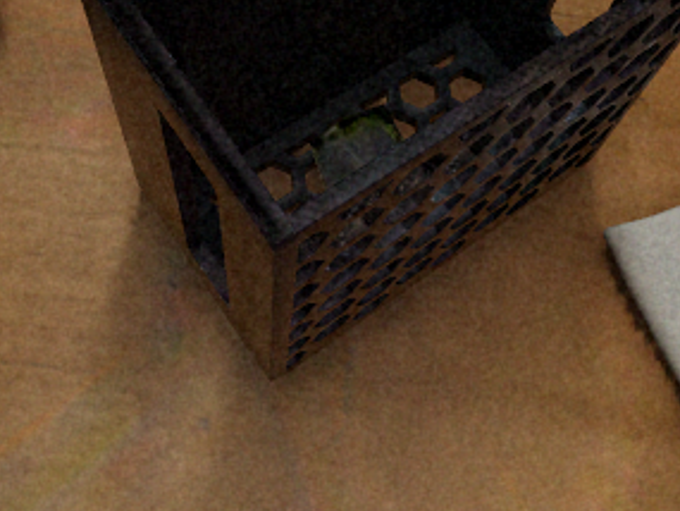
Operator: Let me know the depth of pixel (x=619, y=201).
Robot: 0.340m
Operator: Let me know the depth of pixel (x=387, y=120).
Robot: 0.327m
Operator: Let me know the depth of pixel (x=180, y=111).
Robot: 0.193m
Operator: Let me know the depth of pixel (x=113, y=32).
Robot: 0.206m
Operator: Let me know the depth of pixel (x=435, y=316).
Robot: 0.323m
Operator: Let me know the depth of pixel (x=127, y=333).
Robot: 0.314m
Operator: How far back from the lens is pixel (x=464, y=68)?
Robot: 0.343m
